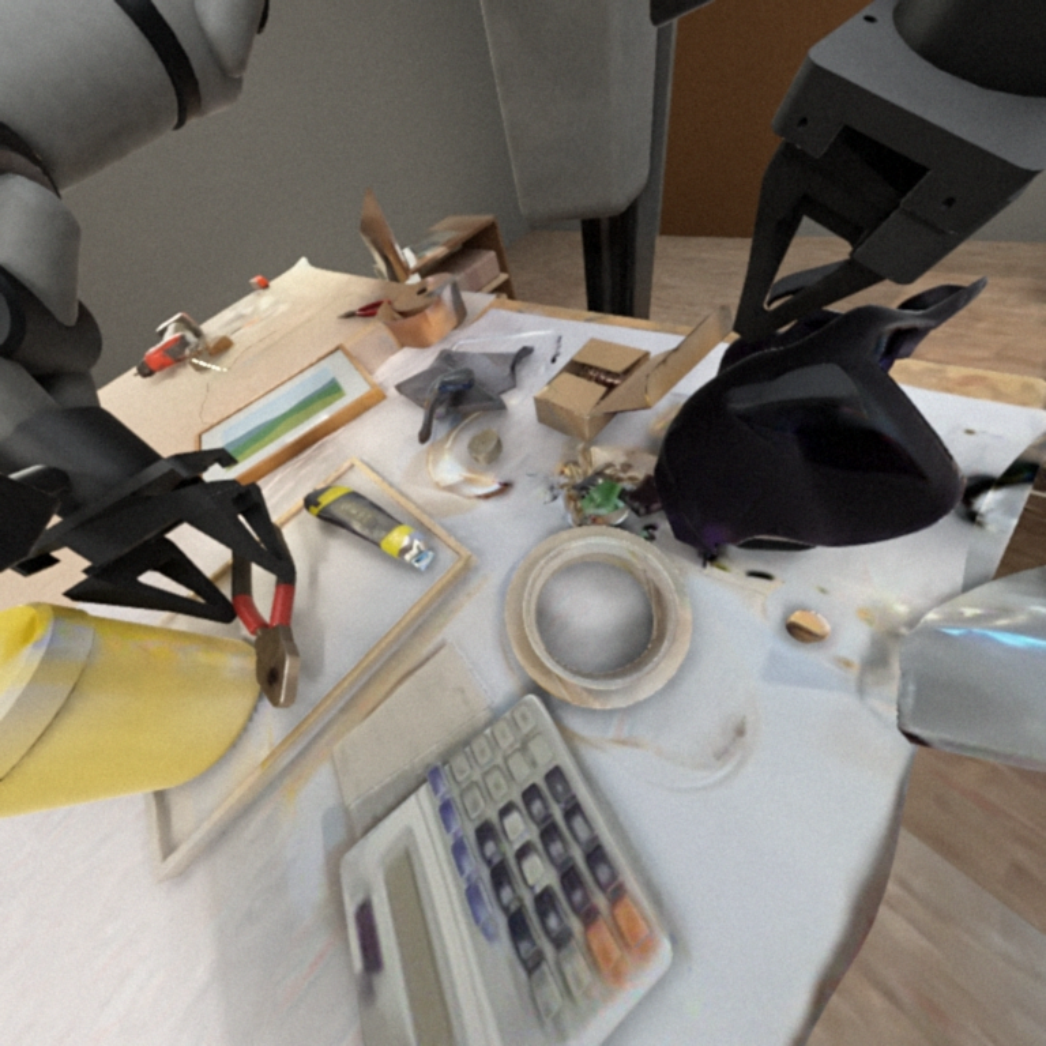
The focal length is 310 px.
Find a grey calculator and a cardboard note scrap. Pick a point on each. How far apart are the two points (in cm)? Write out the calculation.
Grey calculator: pixel (480, 949), depth ≈ 13.5 cm
Cardboard note scrap: pixel (402, 741), depth ≈ 19.8 cm
Difference across the image ≈ 7.4 cm
Depth difference = 19.8 - 13.5 = 6.3 cm
Straight-line distance = √(difference across the image² + depth difference²) = √(7.4² + 6.3²) = 9.7 cm
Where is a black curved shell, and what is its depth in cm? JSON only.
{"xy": [787, 470], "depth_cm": 16.1}
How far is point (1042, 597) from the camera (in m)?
0.149
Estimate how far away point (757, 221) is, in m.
0.136
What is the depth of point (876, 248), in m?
0.098
